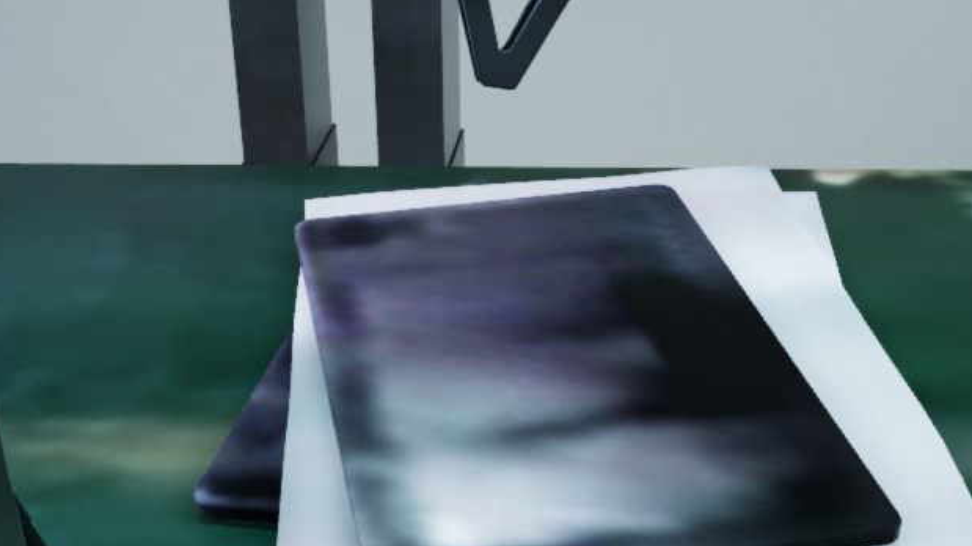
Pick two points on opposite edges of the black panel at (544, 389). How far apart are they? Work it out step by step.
Actual span ≈ 15.5 cm
Opposite edges: (333, 419), (789, 355)
Span in the image = √((789 - 333)² + (419 - 355)²) = 460 px
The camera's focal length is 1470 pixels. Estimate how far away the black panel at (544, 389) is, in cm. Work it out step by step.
Distance = focal length × actual span / span in the image = 1470 × 15.5 / 460 = 49.5 cm
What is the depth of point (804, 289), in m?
0.55
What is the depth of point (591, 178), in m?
0.63
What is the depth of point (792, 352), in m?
0.51
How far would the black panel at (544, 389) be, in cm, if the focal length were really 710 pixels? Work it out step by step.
Distance = focal length × actual span / span in the image = 710 × 15.5 / 460 = 23.9 cm
